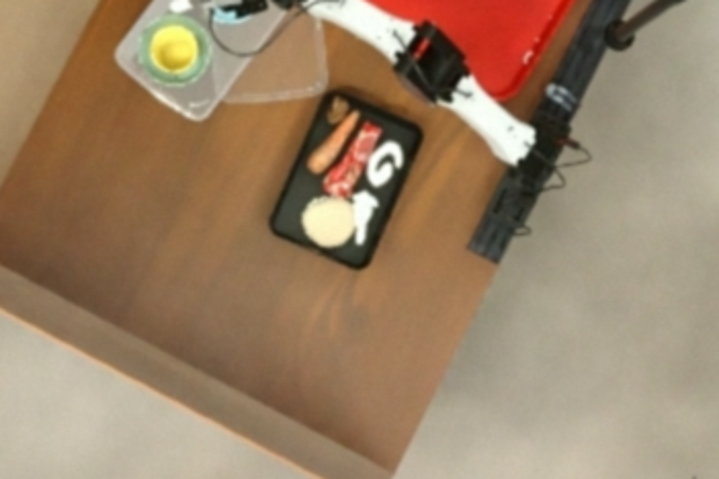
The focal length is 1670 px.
I'd like to know the width of the black bin seen at 300,181. [meters] Round it. Use a full sentence.
Side to side, the width of the black bin seen at 300,181 is about 0.2 metres.
Quick question, how long is the black bin seen at 300,181? [meters] Round it. Use a full sentence.
The physical length of the black bin seen at 300,181 comes to roughly 0.3 metres.
Tell me if the cream round disc seen at 334,224 would slide into a 0.04 metres opening without touching the sides. Yes or no?
no
Distance of the orange brown carrot seen at 320,154 from the lens? [meters] Round it. Use a full sentence.
The orange brown carrot seen at 320,154 sits 2.8 metres from the camera.
